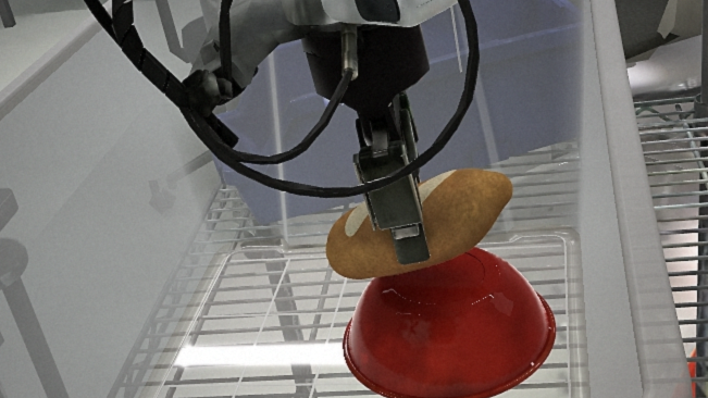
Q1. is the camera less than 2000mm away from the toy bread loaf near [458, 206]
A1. yes

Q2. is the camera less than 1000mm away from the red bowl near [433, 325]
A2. yes

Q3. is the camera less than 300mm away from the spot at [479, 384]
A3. no

